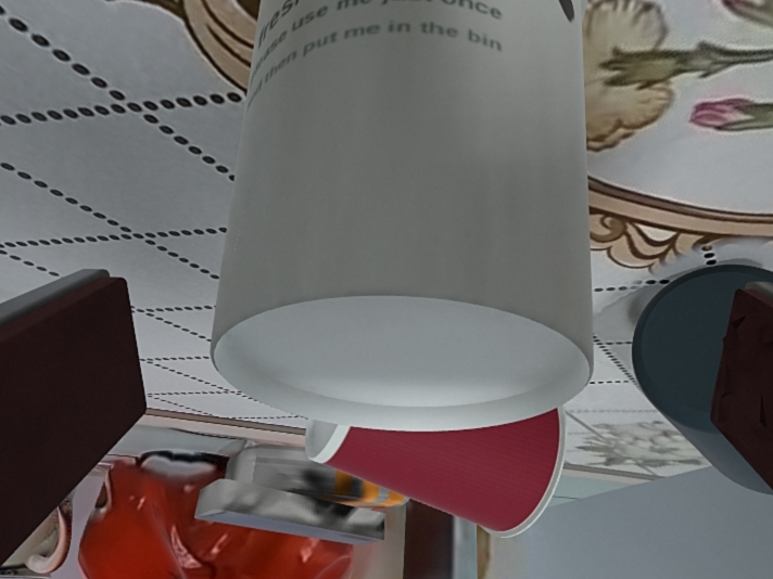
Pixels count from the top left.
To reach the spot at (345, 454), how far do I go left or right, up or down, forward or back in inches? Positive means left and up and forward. (1.5, -4.3, 5.1)
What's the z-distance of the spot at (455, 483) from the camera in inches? 9.8
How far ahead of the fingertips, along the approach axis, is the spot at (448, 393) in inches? 0.5
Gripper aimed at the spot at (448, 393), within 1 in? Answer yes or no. yes
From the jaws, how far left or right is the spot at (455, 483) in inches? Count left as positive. -0.4
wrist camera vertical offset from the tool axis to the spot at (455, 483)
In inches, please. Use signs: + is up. -5.0
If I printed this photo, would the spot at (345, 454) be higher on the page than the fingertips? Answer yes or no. no
